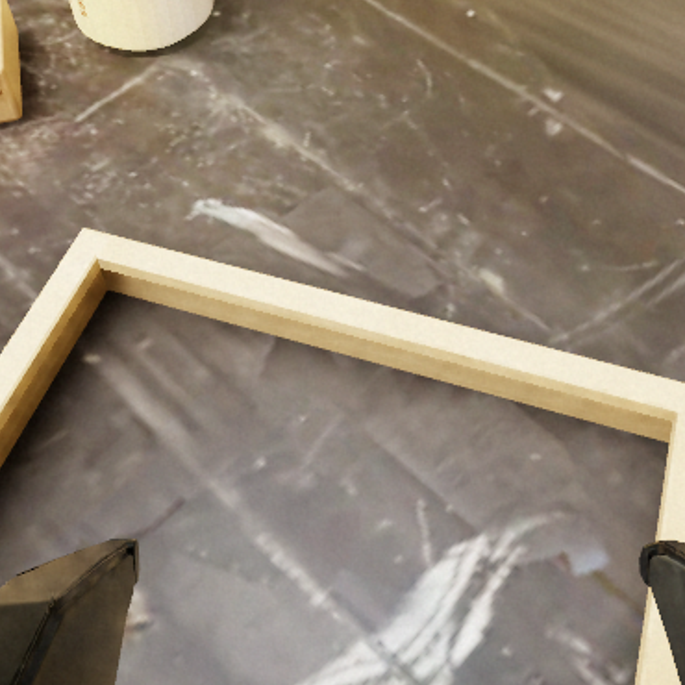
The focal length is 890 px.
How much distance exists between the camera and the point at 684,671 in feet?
0.314

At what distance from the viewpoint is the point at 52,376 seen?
294mm

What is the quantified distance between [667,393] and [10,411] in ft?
0.634

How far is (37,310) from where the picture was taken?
279 millimetres

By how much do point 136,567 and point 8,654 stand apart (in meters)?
0.035

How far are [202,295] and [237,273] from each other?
14mm

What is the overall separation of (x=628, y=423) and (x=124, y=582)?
21.2cm

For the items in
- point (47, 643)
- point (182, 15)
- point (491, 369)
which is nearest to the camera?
point (47, 643)

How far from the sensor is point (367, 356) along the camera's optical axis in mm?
297

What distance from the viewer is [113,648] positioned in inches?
3.73

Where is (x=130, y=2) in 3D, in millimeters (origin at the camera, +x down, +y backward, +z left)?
(-140, -365, 87)

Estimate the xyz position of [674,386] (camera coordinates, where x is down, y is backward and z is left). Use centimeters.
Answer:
(1.3, -26.2, -9.7)

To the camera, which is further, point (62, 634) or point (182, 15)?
point (182, 15)

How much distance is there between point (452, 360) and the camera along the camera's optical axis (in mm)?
273

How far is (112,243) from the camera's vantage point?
0.966 ft

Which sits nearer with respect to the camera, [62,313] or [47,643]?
[47,643]

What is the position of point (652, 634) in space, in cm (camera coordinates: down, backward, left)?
(7.2, -22.2, -7.6)

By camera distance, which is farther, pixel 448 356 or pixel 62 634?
pixel 448 356

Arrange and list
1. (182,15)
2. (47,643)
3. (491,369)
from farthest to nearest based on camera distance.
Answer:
(182,15) → (491,369) → (47,643)

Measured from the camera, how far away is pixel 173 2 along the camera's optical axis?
37.2cm

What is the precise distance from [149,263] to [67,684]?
222 millimetres

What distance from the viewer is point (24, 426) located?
0.285m

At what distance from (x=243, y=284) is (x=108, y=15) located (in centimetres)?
16.1
